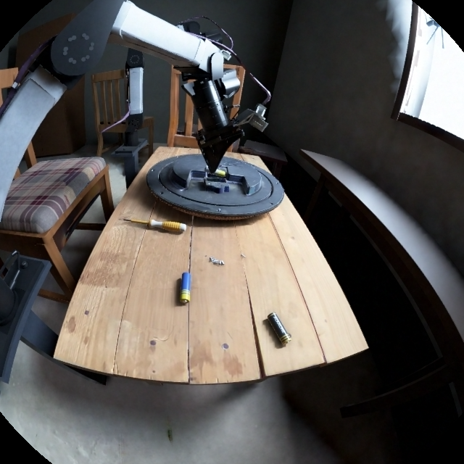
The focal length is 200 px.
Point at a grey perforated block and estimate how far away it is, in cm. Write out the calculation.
Location: (220, 184)
Edges: (204, 184), (229, 186)
Size in the image = √((229 − 204)² + (186 − 184)²) = 25 px
Real size ≈ 6.1 cm
Depth = focal length × real size / size in the image = 200 × 6.1 / 25 = 48.8 cm
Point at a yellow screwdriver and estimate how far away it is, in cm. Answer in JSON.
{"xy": [162, 225], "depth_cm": 38.3}
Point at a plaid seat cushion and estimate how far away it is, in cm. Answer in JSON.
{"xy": [54, 180], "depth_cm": 40.3}
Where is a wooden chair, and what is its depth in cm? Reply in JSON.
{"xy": [50, 243], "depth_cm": 32.5}
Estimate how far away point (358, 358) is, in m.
0.626
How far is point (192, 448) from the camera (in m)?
0.338
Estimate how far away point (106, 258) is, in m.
0.306
